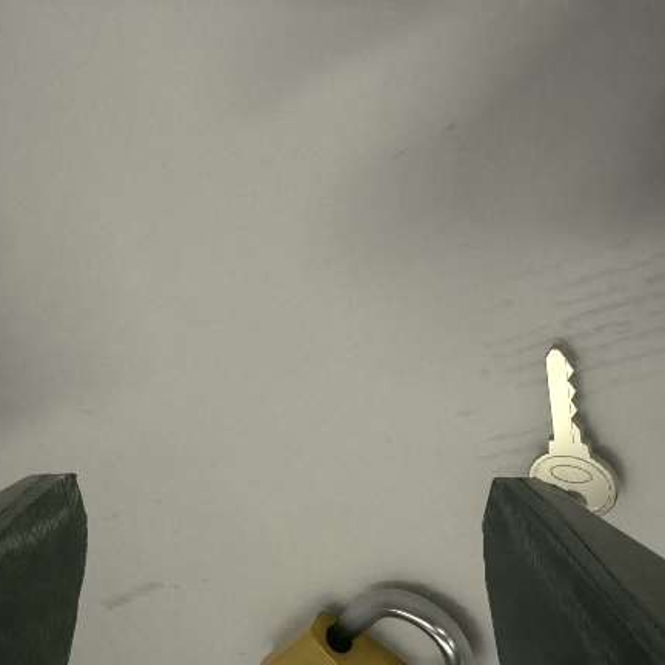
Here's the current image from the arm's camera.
1. How far are the pincers' tips from pixel x=297, y=656?
Options: 0.07 m | 0.13 m | 0.04 m | 0.23 m
0.13 m
2. Which is nearer the fingertip pads, pixel x=330, y=642 or the silver keys at x=567, y=456?
Options: the silver keys at x=567, y=456 | pixel x=330, y=642
the silver keys at x=567, y=456
